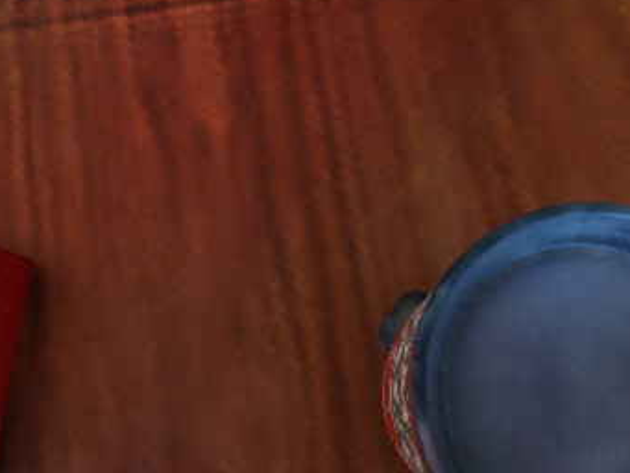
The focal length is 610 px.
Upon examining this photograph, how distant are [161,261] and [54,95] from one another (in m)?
0.069

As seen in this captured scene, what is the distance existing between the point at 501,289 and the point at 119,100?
0.472 feet

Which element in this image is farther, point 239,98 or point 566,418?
point 239,98

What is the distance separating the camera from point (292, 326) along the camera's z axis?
18.6 cm

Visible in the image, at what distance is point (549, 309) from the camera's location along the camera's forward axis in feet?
0.375

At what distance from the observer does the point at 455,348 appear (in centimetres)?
11.3

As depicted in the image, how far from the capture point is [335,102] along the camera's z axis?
0.200 meters

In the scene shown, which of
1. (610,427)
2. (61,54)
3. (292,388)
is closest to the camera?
(610,427)

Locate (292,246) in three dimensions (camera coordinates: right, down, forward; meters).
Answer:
(-0.007, 0.003, 0.191)

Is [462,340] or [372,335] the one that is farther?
[372,335]

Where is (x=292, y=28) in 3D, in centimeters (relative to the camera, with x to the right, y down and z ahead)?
(-0.8, -7.1, 20.6)

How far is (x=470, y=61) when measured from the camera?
0.660 feet

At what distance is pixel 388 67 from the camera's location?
202mm

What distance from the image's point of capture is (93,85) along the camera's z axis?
0.204 metres

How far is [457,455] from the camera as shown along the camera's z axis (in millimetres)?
110

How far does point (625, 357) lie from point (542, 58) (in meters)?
0.122

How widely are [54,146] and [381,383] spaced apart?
0.420 feet
